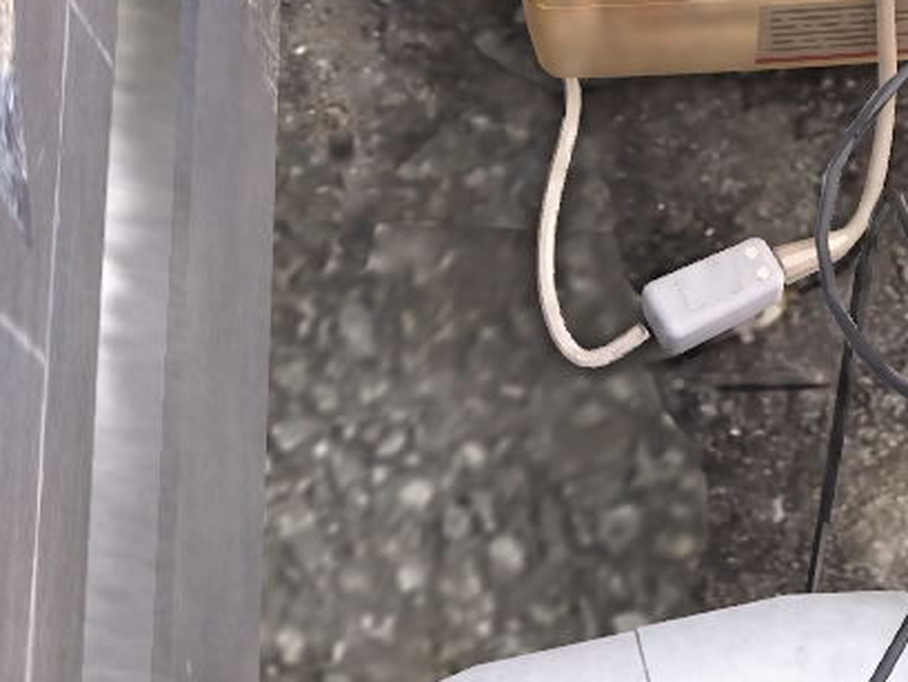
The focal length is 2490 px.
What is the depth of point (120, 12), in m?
1.215
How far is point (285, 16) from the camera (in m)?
1.465
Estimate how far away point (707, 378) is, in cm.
138.5
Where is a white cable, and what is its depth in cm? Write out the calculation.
Pixel: (724, 314)
Edges: (717, 253), (749, 317)
Span in the image = sqrt((749 - 717)**2 + (317 - 253)**2) = 72 px
Physical span ~ 4.2 cm
Distance from the camera = focal length * physical span / span in the image = 2490 * 4.2 / 72 = 145.2 cm
